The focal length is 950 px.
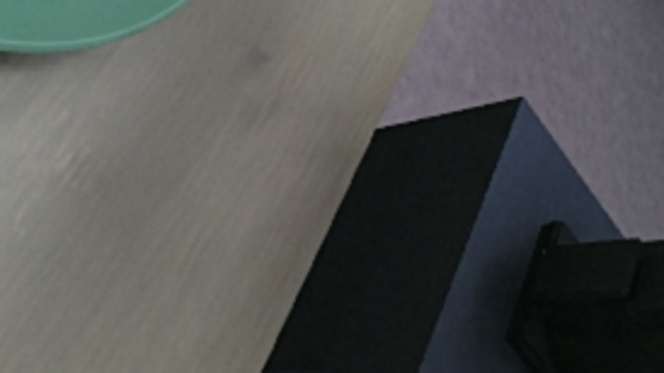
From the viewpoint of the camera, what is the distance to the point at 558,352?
0.38 meters

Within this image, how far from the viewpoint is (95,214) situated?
0.25 metres

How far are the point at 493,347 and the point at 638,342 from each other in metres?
0.05

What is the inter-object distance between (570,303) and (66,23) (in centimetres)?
22.8

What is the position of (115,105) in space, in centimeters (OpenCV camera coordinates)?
(-6.0, -2.2, 25.8)

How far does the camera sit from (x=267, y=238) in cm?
29.4

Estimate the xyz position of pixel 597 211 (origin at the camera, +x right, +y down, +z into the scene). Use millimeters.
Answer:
(122, 11, 450)

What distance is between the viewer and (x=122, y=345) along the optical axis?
251 millimetres

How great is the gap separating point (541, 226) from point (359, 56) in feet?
0.42

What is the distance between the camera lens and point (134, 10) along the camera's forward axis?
24.4 cm

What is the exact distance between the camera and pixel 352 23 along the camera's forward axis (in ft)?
1.10

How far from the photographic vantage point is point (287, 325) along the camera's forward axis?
0.41 meters

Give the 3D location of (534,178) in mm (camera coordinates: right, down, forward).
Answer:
(86, -4, 415)

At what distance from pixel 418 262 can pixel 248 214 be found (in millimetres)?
113

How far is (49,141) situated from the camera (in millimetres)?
242

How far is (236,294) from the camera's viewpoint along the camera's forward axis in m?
0.28
